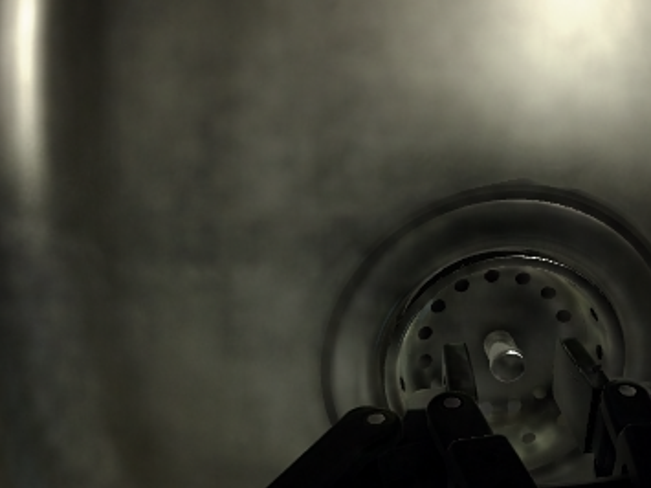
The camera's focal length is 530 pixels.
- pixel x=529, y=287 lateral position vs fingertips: 11 mm to the right
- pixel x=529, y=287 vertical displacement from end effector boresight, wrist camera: 19 mm up
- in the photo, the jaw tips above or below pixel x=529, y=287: below
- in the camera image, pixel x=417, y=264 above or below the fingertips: above
